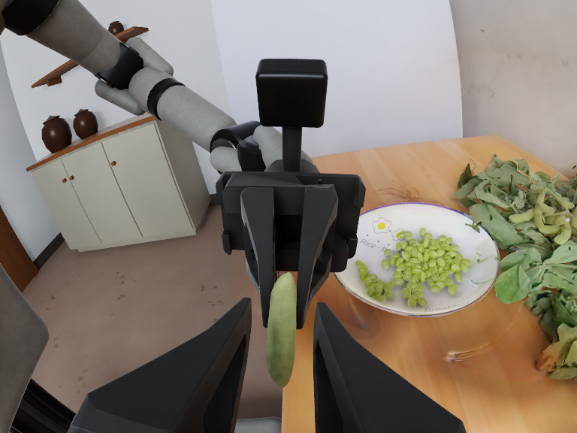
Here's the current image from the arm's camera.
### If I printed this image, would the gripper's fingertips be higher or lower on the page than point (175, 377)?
In the image, the gripper's fingertips appear higher than point (175, 377).

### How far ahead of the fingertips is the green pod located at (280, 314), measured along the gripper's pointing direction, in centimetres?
The gripper's remaining advance to be level with the green pod located at (280, 314) is 0.9cm.

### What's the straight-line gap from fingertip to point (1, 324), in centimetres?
The distance from the fingertips to point (1, 324) is 30.3cm.

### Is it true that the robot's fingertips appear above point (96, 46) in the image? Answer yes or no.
No.

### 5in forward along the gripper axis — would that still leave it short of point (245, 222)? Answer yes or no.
no

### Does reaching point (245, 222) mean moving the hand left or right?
To reach point (245, 222), the hand has to go left.

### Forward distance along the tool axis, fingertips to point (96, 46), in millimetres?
Ignoring sideways offset, point (96, 46) is ahead of the fingertips along the gripper's axis by 276mm.

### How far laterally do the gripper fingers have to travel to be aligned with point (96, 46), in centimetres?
Relative to the jaws, the side-to-side position of point (96, 46) is 27.9cm left.

